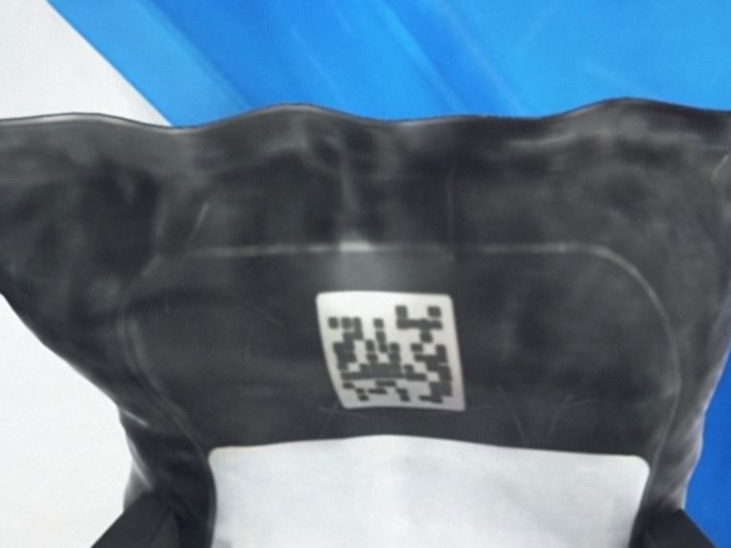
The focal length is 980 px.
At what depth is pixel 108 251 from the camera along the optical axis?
9.7 centimetres

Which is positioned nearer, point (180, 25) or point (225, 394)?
point (225, 394)

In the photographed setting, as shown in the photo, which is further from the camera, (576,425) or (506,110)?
(506,110)

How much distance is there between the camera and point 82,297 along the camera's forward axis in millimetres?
97

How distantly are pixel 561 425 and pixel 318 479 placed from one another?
2.8 cm

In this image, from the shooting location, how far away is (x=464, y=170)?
9.2 centimetres

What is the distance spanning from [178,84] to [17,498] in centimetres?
21.3

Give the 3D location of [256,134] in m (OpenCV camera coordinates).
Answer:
(-0.010, -0.013, 0.091)

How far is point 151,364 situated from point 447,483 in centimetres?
3.4

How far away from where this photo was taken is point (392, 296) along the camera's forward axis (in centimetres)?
9.3

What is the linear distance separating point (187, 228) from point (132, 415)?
0.024m

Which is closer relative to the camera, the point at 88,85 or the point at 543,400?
the point at 543,400

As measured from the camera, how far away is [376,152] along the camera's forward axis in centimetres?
9.0

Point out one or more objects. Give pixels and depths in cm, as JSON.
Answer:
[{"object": "black packet", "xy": [523, 340], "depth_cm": 9.3}]

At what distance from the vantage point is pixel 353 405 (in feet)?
0.326

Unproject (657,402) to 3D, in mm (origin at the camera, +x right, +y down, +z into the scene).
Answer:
(29, 13, 95)

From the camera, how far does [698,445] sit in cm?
10.9

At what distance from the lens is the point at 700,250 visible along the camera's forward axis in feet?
0.308
